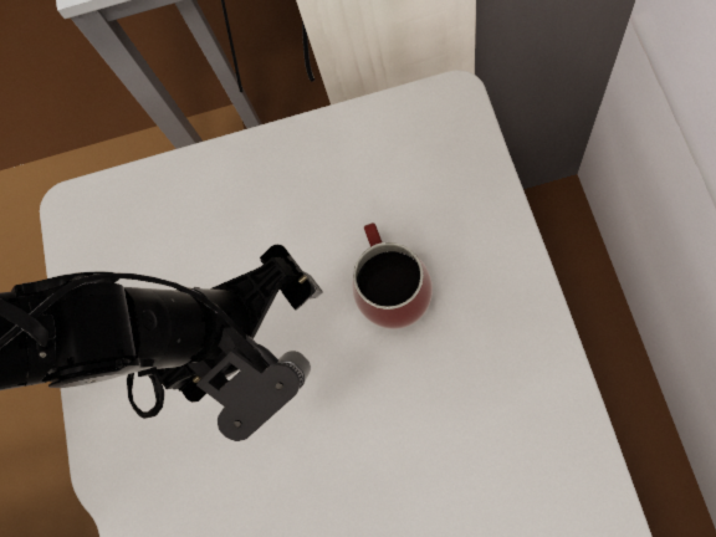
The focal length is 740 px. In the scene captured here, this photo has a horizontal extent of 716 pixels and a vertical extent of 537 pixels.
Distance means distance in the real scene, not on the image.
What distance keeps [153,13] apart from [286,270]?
1.62 meters

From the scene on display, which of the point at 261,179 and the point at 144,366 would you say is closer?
the point at 144,366

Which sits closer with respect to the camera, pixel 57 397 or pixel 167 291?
pixel 167 291

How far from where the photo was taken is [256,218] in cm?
93.4

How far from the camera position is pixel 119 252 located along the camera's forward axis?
945 millimetres

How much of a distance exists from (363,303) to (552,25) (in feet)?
1.93

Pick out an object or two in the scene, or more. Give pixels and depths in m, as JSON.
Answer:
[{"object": "red cup", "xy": [379, 297], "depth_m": 0.832}]

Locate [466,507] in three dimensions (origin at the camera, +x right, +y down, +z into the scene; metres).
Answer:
(0.118, 0.260, 0.793)

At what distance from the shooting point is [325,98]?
1.83 metres

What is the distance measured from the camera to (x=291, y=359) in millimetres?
544

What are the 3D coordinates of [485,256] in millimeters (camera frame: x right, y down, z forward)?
(153, -14, 877)

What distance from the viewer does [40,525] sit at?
1.60 metres

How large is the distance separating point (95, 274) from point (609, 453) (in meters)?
0.58

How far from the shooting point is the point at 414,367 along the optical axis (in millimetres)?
848

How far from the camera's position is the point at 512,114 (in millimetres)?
1341

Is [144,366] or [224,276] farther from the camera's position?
[224,276]

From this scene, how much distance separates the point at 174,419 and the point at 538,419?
0.42 m

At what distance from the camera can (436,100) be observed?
3.121 feet
